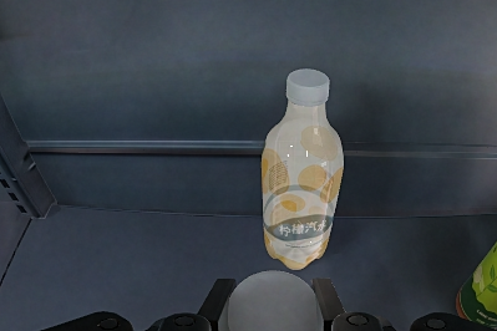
The gripper's remaining advance to be level with the tea bottle near (496, 298) is 0.130 m.
The gripper's remaining advance to be level with the lemon drink bottle near (309, 203) is 0.153 m.
In this image, the tea bottle near (496, 298) sits on the gripper's right.
